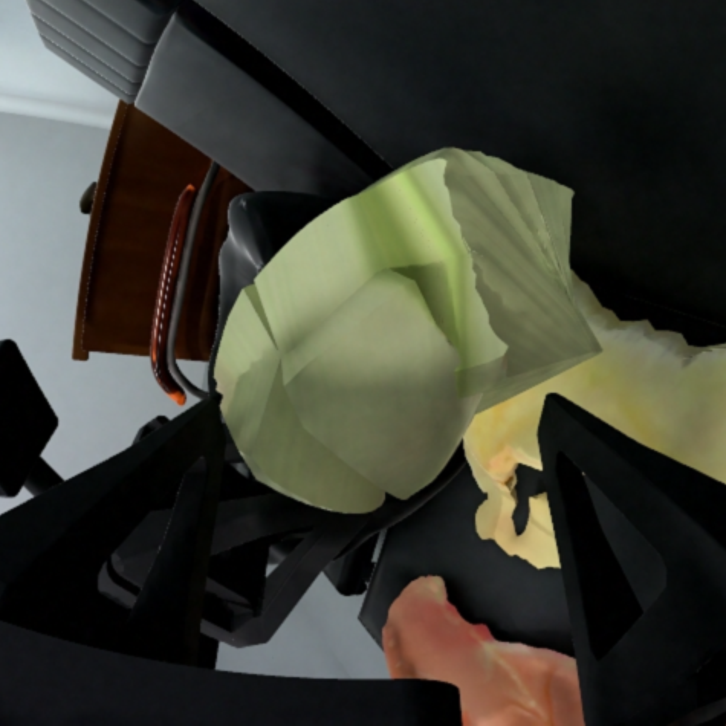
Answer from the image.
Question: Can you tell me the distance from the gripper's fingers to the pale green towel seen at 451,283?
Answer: 3.7 centimetres in a straight line.

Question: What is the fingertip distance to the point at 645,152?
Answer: 17.4 centimetres away.

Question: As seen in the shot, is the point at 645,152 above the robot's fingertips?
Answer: Yes.

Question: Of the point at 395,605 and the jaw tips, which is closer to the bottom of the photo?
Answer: The point at 395,605 is nearer the bottom of the photo than the jaw tips.

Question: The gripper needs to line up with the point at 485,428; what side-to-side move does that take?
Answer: It's 7.7 centimetres right.

